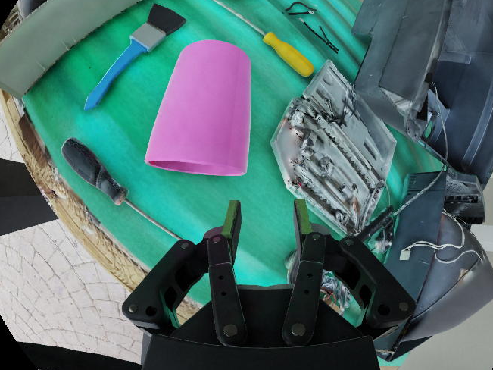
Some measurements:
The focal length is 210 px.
Prompt: How much do the fingers need to go left or right to get in line with the blue brush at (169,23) in millimeters?
Response: left 151 mm

Prompt: Depth to the grey angular slab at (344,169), please. Report lengths in millimeters.
Response: about 334 mm

Prompt: How much reach is still needed along the approach axis to get level with the blue brush in millimeters?
Response: about 185 mm

Prompt: State the up/down offset of the blue brush from the gripper's pointing line in the tool frame. Report lengths in millimeters.
Response: up 195 mm

Prompt: Before approaching pixel (163,161), how far must I move horizontally and vertically to be lined up in millimeters?
Response: left 119 mm, up 10 mm

Prompt: How would you describe where the pink cup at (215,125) is, relative to the fingers, on all three gripper axes in millimeters?
Response: left 44 mm, up 58 mm, forward 38 mm

Prompt: how far left-right is the yellow handled screwdriver at (295,59) relative to the hand
Report lengths in millimeters.
Response: right 46 mm

Prompt: Is the target, the grey angular slab, left or right of where the fingers are?
Response: right

